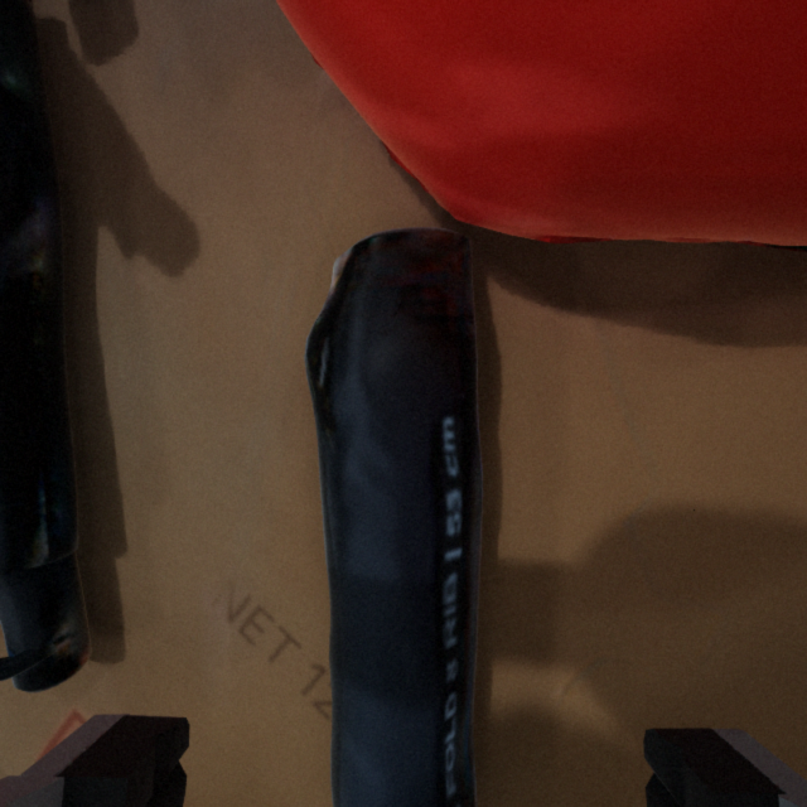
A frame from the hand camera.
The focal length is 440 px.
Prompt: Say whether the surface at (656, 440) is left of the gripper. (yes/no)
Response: no

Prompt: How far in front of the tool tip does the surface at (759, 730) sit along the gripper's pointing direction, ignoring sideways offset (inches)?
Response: 3.7

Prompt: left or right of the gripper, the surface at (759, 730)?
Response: right

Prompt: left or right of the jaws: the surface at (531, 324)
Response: right

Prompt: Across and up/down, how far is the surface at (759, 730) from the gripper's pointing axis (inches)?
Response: right: 5.0, down: 1.9

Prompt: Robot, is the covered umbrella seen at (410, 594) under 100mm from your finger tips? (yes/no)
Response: yes

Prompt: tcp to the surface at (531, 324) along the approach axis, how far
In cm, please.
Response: 8.2

